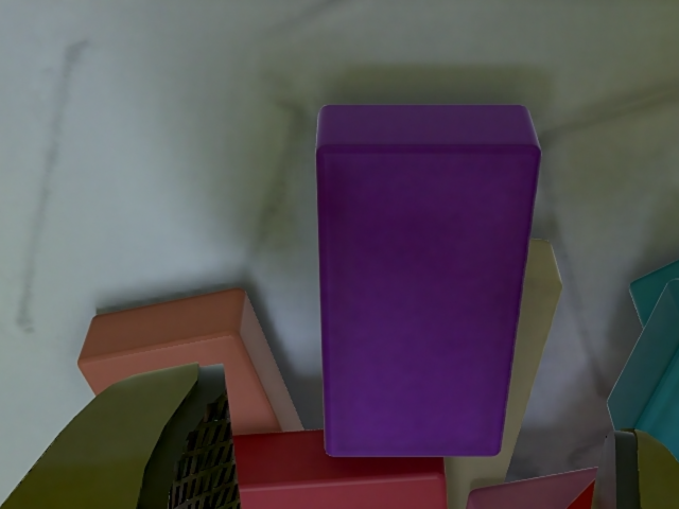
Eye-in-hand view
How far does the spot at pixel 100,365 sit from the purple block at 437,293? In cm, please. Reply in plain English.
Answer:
Around 6 cm.
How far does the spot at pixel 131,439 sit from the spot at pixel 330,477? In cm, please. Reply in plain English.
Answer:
Around 8 cm.
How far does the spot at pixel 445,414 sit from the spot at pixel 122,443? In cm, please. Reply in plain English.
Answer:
Around 8 cm.
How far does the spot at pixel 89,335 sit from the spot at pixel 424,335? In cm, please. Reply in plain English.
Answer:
Around 6 cm.
